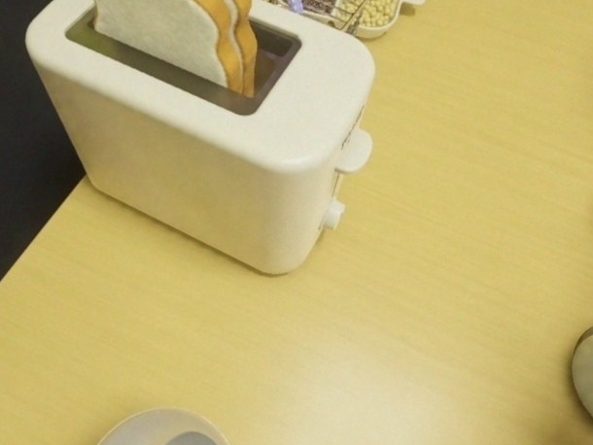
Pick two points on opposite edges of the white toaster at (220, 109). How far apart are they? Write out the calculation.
True size: about 23.2 cm
Edge pixels: (36, 18), (349, 174)
Apparent size = sqrt((349 - 36)^2 + (174 - 18)^2) = 350 px
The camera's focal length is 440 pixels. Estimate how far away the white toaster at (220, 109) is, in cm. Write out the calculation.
Distance from the camera = focal length * true size / apparent size = 440 * 23.2 / 350 = 29.2 cm
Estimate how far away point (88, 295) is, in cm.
38.5
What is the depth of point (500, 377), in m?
0.374
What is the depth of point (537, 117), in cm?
50.9
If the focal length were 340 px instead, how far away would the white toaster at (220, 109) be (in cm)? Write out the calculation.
Distance from the camera = focal length * true size / apparent size = 340 * 23.2 / 350 = 22.5 cm
